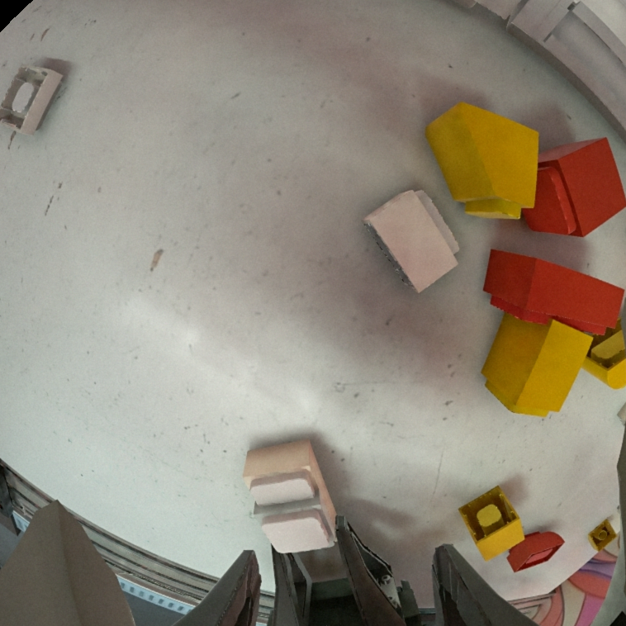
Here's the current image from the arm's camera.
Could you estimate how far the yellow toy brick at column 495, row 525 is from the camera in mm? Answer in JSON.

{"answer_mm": 140}

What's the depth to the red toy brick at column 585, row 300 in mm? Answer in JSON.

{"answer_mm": 93}

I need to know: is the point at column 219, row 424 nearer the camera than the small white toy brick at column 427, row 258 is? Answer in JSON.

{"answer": false}

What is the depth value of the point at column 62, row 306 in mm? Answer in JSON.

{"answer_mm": 120}

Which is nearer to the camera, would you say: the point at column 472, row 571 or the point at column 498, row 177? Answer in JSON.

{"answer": "point at column 472, row 571"}

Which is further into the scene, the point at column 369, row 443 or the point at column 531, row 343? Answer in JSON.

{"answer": "point at column 369, row 443"}

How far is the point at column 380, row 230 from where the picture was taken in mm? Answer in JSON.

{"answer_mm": 102}

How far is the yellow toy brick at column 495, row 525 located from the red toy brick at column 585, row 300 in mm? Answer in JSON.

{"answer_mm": 147}

